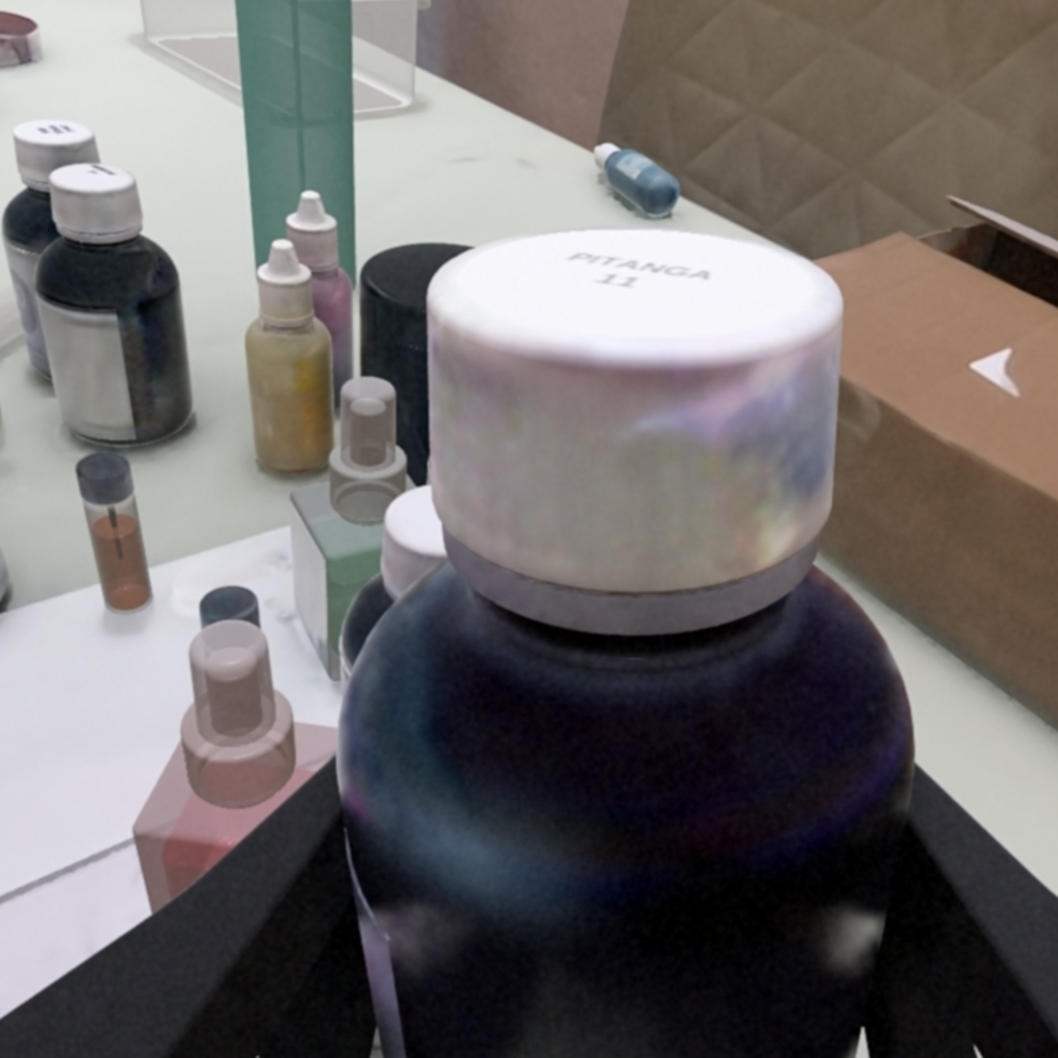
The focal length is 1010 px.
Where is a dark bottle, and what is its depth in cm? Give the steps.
Location: (129, 380)
Endpoints: (101, 234), (125, 446)
Apparent size = √((125 − 101)² + (446 − 234)²) = 213 px
Actual size ≈ 8.3 cm
Depth = focal length × actual size ÷ apparent size = 1010 × 8.3 ÷ 213 = 39.4 cm
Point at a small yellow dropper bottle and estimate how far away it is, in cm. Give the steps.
Location: (277, 370)
Endpoints: (249, 396), (333, 393)
Apparent size = √((333 − 249)² + (396 − 393)²) = 84 px
Actual size ≈ 3.1 cm
Depth = focal length × actual size ÷ apparent size = 1010 × 3.1 ÷ 84 = 37.3 cm
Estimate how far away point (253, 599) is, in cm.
26.4
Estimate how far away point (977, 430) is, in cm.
35.1
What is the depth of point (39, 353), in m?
0.41
